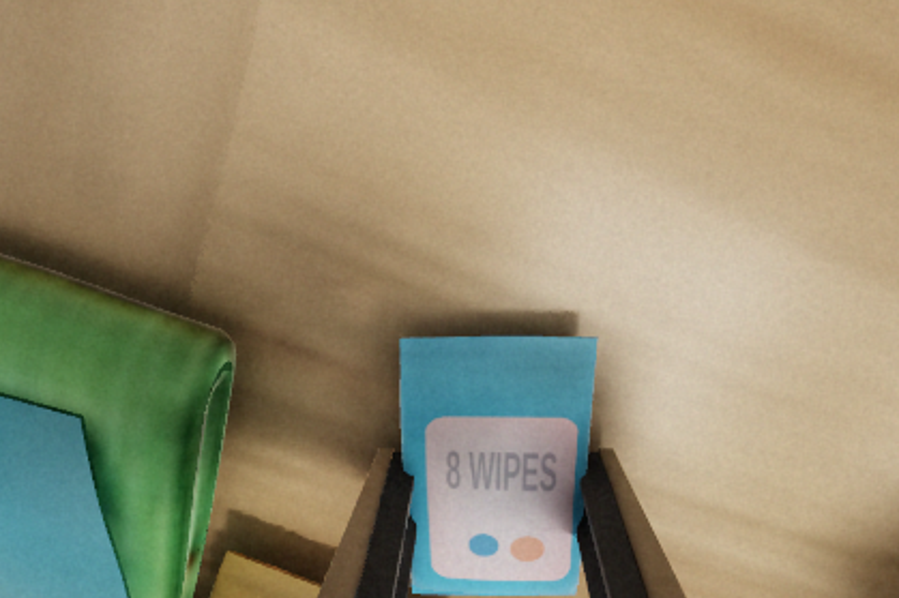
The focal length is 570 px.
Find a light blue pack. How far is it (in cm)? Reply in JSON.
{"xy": [503, 401], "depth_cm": 14.8}
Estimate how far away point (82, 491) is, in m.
0.147
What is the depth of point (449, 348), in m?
0.153
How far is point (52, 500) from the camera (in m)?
0.146
